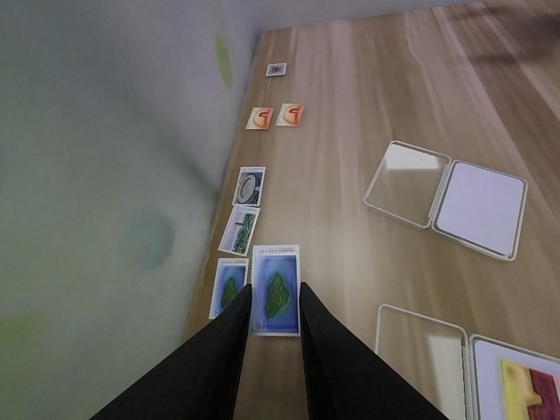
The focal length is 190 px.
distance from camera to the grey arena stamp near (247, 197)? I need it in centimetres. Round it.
20 centimetres
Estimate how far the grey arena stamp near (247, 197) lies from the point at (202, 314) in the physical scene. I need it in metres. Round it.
0.12 metres
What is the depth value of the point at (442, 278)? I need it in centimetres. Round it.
15 centimetres
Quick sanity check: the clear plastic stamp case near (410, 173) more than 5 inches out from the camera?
yes
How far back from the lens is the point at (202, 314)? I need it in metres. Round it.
0.16 metres
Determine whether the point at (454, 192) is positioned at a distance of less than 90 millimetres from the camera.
no
